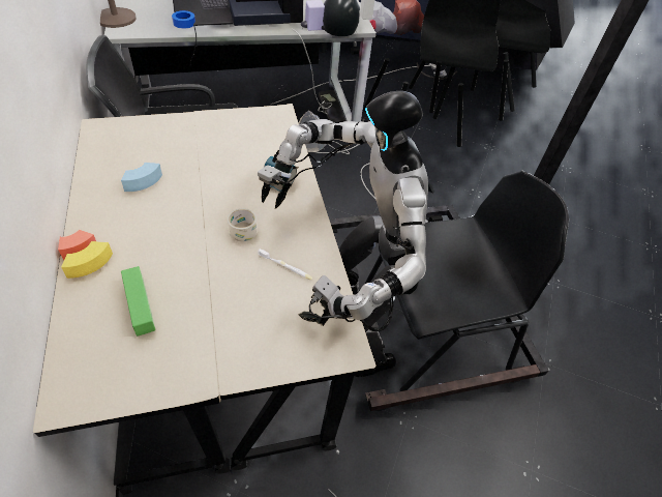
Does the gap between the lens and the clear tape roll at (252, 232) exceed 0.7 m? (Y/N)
Y.

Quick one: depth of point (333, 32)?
2.55 m or so.

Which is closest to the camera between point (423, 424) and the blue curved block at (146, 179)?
Going with the blue curved block at (146, 179).

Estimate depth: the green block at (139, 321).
1.25 m, roughly.

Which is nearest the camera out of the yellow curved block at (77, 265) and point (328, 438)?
the yellow curved block at (77, 265)

